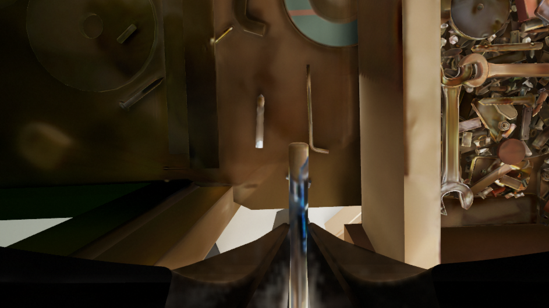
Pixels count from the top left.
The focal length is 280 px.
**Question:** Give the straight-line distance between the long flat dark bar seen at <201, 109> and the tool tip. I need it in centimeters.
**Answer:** 19.0 centimetres

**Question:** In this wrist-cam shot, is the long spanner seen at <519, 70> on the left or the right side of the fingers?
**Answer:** right

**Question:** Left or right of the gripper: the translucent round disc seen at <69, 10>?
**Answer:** left

